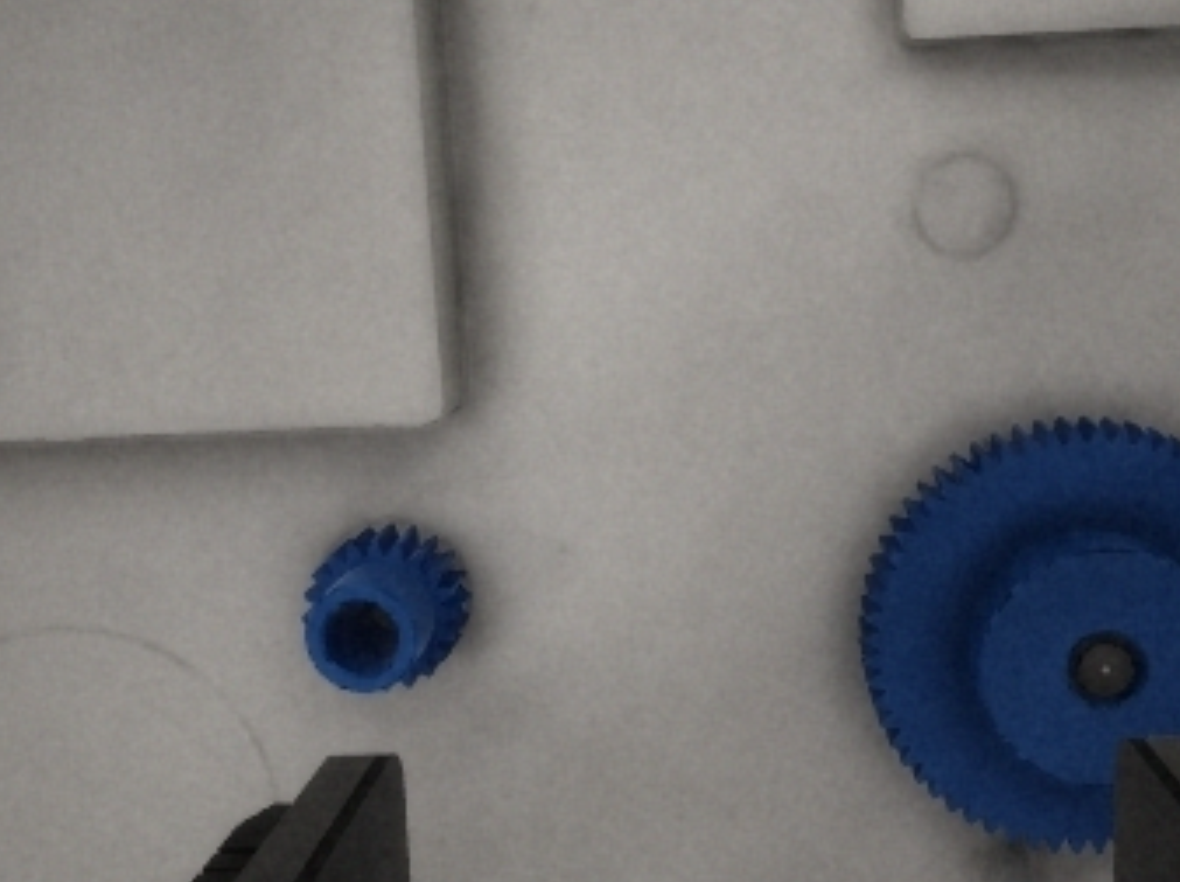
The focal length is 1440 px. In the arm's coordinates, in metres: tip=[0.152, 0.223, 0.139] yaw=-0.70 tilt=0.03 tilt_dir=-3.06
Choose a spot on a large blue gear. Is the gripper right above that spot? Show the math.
Large blue gear: pixel (1027, 596)
Where the gripper would land: (756, 641)
Gap right in the image ≈ 0.037 m
Gap up in the image ≈ 0.012 m
Image right, in the arm's axes = (cos(yaw), sin(yaw)) = (cos(-0.70), sin(-0.70)) = (0.765, -0.644)
Image up, in the arm's axes = (-sin(yaw), cos(yaw)) = (0.644, 0.765)
Move = gap right × image right + gap up × image up = 0.037 × (0.765, -0.644) + 0.012 × (0.644, 0.765) = (0.036, -0.015) m
Goal = tip + move = (0.152, 0.223) + (0.036, -0.015) = (0.188, 0.208) m
Distance to move = √(0.036² + (-0.015)²) = 0.039 m
Lined up (within 0.02 m)? 0.039 ≥ 0.02, so no
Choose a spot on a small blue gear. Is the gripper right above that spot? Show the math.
Small blue gear: pixel (383, 659)
Where the gripper would land: (756, 641)
Gap right in the image ≈ -0.052 m
Gap up in the image ≈ 0.003 m
Image right, in the arm's axes = (cos(yaw), sin(yaw)) = (cos(-0.70), sin(-0.70)) = (0.765, -0.644)
Image up, in the arm's axes = (-sin(yaw), cos(yaw)) = (0.644, 0.765)
Move = gap right × image right + gap up × image up = -0.052 × (0.765, -0.644) + 0.003 × (0.644, 0.765) = (-0.038, 0.036) m
Goal = tip + move = (0.152, 0.223) + (-0.038, 0.036) = (0.114, 0.259) m
Distance to move = √((-0.038)² + 0.036²) = 0.052 m
Lined up (within 0.02 m)? 0.052 ≥ 0.02, so no
